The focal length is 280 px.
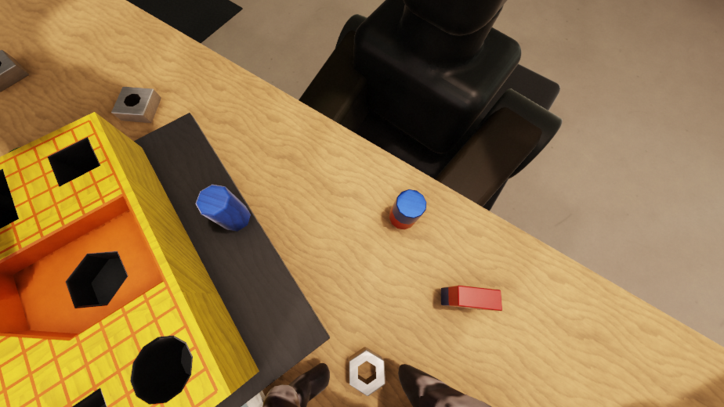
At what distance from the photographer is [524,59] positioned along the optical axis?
4.276ft

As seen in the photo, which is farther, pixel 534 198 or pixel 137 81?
pixel 534 198

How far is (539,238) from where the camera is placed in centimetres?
101.9

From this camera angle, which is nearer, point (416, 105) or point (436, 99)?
point (436, 99)

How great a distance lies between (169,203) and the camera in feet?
0.518

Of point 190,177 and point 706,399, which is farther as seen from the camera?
point 706,399

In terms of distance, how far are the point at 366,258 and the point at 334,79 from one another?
38.9 cm

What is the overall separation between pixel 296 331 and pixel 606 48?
1.854 metres

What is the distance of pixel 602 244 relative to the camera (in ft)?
3.367

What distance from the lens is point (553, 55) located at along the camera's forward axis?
1322 mm

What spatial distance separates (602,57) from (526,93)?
1069mm

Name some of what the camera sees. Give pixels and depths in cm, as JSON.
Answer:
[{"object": "blue-red cylinder", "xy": [410, 211], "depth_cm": 18.3}, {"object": "square nut", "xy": [143, 109], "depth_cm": 22.0}, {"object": "red-blue rectangular block", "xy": [490, 295], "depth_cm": 16.9}, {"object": "hex nut", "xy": [355, 358], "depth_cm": 17.0}]

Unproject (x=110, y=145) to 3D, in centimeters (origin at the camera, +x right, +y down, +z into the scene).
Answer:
(-12.7, -2.9, 13.2)

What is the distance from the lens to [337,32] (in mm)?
1302

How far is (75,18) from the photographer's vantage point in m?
0.265

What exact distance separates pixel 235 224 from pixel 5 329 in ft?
0.318

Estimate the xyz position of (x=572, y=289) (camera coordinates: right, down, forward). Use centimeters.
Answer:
(14.8, 6.2, 20.5)

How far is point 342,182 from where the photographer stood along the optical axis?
22.2cm
